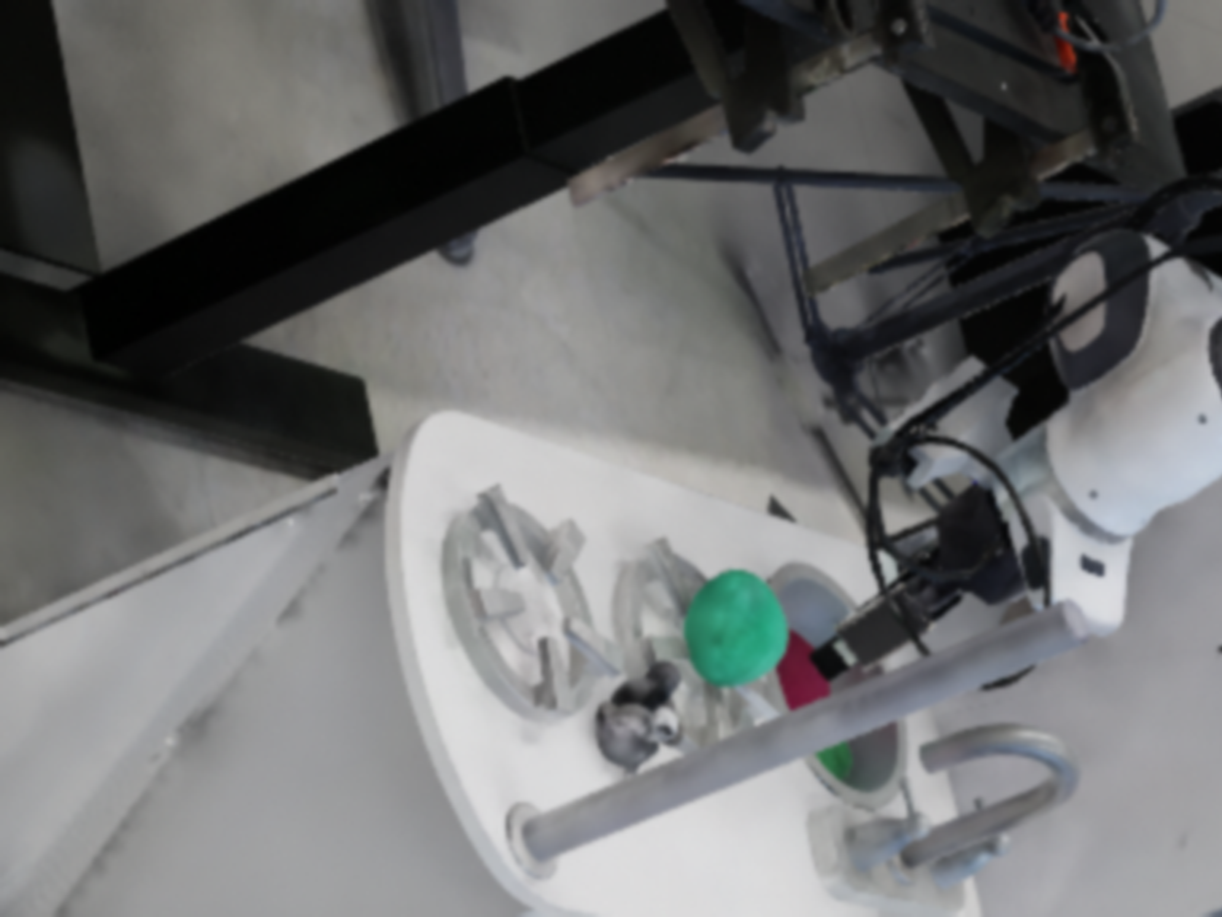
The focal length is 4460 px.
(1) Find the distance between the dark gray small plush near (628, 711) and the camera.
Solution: roughly 2.55 m
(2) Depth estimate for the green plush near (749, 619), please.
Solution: roughly 2.62 m
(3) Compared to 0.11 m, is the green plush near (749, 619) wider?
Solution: no
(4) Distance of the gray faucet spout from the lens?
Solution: roughly 2.76 m
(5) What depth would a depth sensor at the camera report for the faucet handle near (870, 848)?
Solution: roughly 2.72 m
